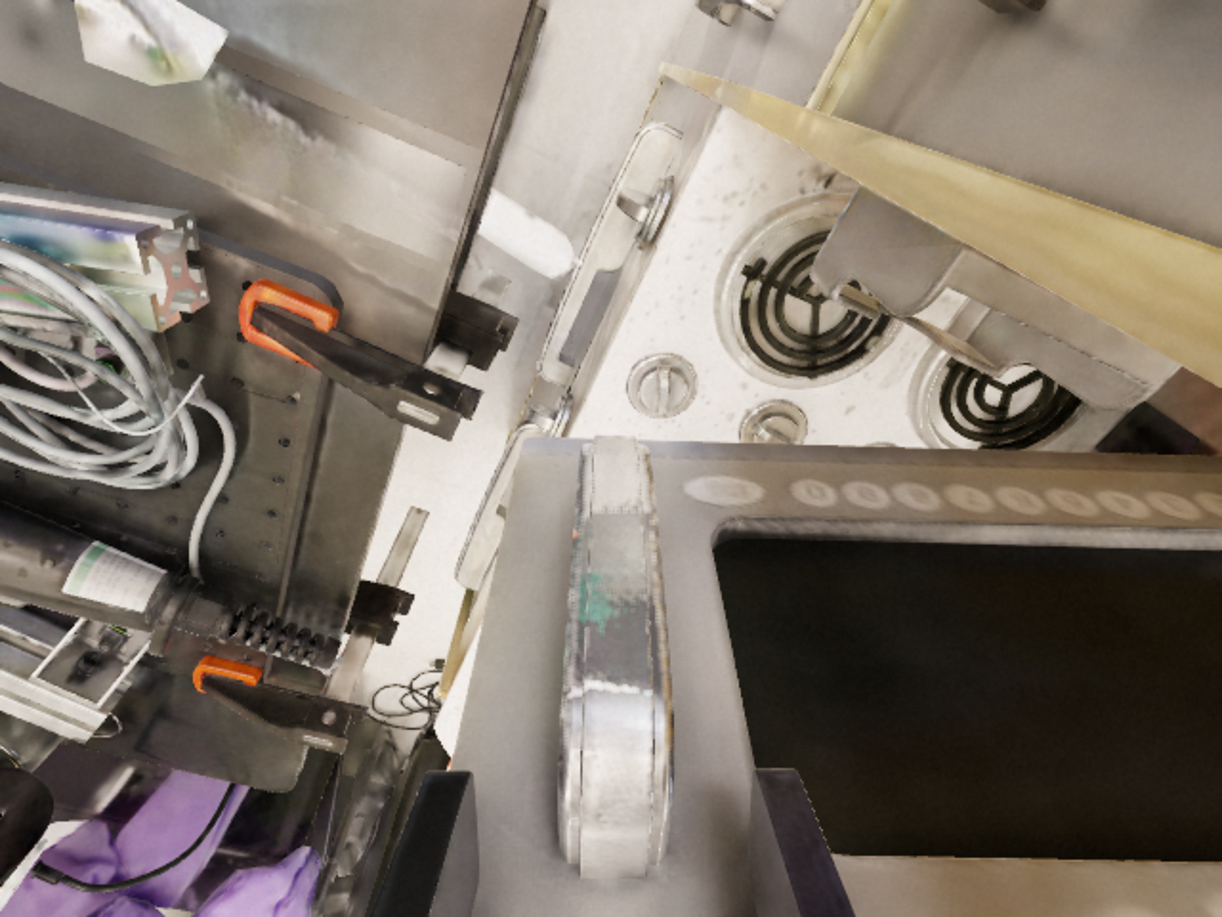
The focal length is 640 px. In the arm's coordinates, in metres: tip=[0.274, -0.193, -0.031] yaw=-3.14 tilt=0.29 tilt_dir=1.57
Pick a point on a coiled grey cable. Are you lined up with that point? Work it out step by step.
Coiled grey cable: at (102, 318)
Where the gripper would land: (612, 775)
Offset right in the image ~ -0.179 m
Offset up in the image ~ 0.020 m
Image right, in the arm's axes = (cos(yaw), sin(yaw)) = (cos(-3.14), sin(-3.14)) = (-1.000, -0.002)
Image up, in the arm's axes = (-sin(yaw), cos(yaw)) = (0.002, -1.000)
Move = offset right * image right + offset up * image up = -0.179 * (-1.000, -0.002) + 0.020 * (0.002, -1.000) = (0.179, -0.020) m
Goal = tip + move = (0.274, -0.193) + (0.179, -0.020) = (0.453, -0.213) m
Length of the move = sqrt(0.179**2 + (-0.020)**2) = 0.180 m
Lined up (within 0.02 m)? 0.180 >= 0.02, so no
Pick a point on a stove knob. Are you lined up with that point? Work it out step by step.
Stove knob: at (663, 392)
Where the gripper would land: (612, 775)
Offset right in the image ~ 0.038 m
Offset up in the image ~ -0.108 m, ignoring height (the point only appears above the landing spot because of the viewpoint)
Image right, in the arm's axes = (cos(yaw), sin(yaw)) = (cos(-3.14), sin(-3.14)) = (-1.000, -0.002)
Image up, in the arm's axes = (-sin(yaw), cos(yaw)) = (0.002, -1.000)
Move = offset right * image right + offset up * image up = 0.038 * (-1.000, -0.002) + (-0.108) * (0.002, -1.000) = (-0.038, 0.108) m
Goal = tip + move = (0.274, -0.193) + (-0.038, 0.108) = (0.236, -0.085) m
Length of the move = sqrt((-0.038)**2 + 0.108**2) = 0.114 m
Lined up (within 0.02 m)? 0.114 >= 0.02, so no
